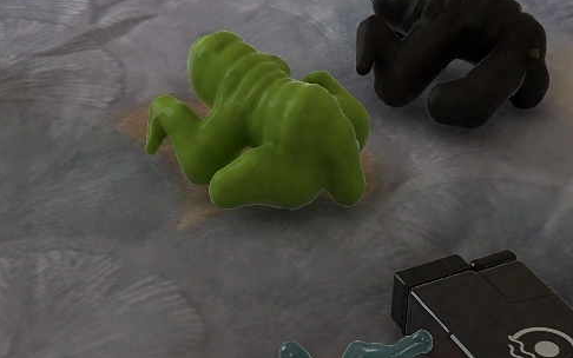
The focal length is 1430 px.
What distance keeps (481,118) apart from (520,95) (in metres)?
0.01

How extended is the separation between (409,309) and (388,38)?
85mm

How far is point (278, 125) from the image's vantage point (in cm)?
28.2

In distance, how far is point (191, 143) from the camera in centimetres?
29.1

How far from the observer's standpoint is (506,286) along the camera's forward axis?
0.26 m

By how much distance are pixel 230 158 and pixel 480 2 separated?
70 mm

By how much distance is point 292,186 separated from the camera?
0.931 ft

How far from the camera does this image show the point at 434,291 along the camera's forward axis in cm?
25.3

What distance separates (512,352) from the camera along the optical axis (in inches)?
9.45

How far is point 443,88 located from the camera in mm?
313

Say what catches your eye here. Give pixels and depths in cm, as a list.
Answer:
- black dinosaur toy (502, 70): 31.4 cm
- lime green animal toy (289, 114): 28.0 cm

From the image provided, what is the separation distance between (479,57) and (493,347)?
9.9 cm

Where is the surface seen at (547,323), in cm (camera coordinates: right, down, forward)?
(4.5, 2.5, 24.7)

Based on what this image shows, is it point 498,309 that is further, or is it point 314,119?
point 314,119

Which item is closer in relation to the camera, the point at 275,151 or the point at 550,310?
the point at 550,310

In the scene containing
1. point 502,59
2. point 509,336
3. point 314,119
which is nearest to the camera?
point 509,336

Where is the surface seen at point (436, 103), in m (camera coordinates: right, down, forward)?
(0.033, -0.017, 0.313)

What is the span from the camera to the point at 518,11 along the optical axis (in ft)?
1.05
